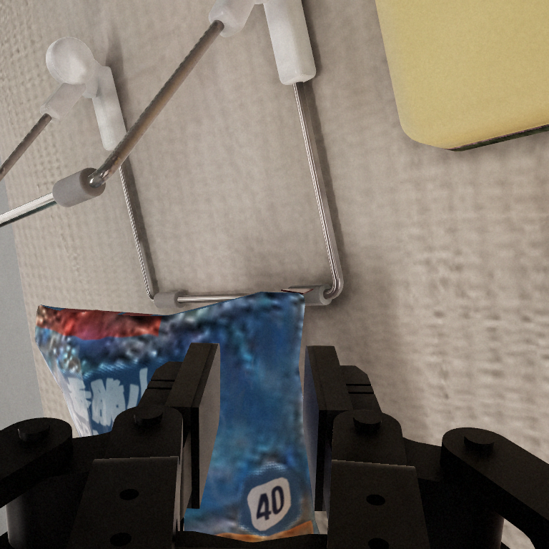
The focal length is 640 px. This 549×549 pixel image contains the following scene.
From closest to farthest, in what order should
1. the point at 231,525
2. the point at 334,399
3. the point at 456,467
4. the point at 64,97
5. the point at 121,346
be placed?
the point at 456,467 < the point at 334,399 < the point at 231,525 < the point at 121,346 < the point at 64,97

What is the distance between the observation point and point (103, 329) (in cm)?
24.9

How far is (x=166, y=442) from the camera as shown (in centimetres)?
10.7

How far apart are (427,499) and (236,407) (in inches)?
4.87

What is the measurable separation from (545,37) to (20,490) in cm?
15.8

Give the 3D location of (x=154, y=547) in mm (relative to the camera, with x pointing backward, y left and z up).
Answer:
(-74, 14, -32)

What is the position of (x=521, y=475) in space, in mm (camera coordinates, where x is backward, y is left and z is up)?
(-100, -38, -31)

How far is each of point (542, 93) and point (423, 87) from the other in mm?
35

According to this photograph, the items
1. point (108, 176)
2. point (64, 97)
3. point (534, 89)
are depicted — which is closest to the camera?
point (534, 89)

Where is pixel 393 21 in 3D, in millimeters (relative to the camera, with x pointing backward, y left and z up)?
(-193, -36, 76)

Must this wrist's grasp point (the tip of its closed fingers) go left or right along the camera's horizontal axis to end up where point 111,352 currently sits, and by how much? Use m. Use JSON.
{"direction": "left", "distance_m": 0.058}

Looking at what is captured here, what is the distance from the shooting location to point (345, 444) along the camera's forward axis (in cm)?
10.8

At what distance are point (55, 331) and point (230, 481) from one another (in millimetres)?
97

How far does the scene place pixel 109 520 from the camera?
79mm

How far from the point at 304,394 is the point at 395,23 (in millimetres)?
114

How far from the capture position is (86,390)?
0.243 meters

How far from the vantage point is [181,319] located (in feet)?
0.778

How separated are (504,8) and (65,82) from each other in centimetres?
23.6

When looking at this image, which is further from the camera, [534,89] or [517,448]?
[534,89]

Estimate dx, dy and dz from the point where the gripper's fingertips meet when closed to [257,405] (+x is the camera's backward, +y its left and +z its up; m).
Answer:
(-0.073, 0.003, -0.018)

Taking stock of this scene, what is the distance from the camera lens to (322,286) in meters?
0.266

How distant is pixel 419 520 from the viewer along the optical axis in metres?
0.081

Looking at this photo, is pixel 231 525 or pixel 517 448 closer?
pixel 517 448

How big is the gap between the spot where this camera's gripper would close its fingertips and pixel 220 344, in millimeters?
77

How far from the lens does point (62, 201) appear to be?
20.3cm

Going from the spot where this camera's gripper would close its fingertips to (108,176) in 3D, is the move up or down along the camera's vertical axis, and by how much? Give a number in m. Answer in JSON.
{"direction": "up", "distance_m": 0.058}

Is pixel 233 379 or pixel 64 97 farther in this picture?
pixel 64 97
